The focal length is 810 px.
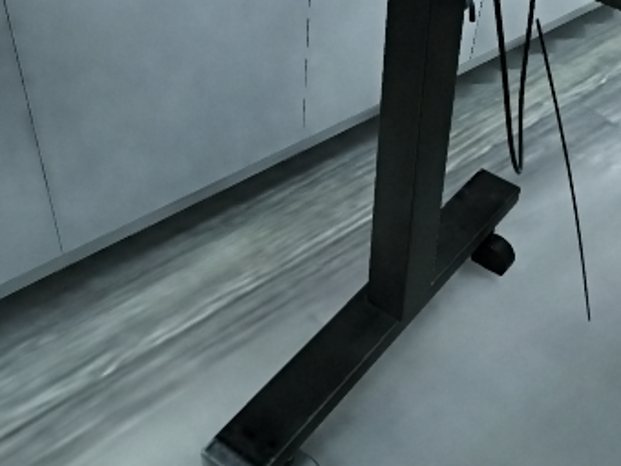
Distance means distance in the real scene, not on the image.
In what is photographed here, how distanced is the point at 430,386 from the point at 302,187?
0.424 m

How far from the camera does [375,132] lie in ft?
4.751

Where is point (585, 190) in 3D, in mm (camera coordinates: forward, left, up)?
(1357, -473, 72)

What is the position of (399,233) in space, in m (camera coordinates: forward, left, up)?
(0.921, -0.102, 0.000)

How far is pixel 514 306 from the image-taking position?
116.3 cm

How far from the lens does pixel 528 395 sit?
1.051 metres

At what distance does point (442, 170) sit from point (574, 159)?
601 mm

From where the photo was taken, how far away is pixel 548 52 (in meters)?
1.682

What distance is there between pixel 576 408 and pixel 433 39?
1.813ft

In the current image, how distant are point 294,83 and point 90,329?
1.445ft

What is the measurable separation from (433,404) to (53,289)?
0.543m

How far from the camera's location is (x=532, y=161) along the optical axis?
1.408 m

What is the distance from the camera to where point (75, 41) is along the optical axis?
35.18 inches

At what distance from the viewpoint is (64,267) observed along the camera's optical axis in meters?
1.184

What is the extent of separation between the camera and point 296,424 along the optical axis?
35.76 inches

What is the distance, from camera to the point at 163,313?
113.1 cm

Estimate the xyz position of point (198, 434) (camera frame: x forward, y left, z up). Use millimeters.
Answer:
(998, 134, -241)

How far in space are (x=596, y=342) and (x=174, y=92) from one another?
668mm
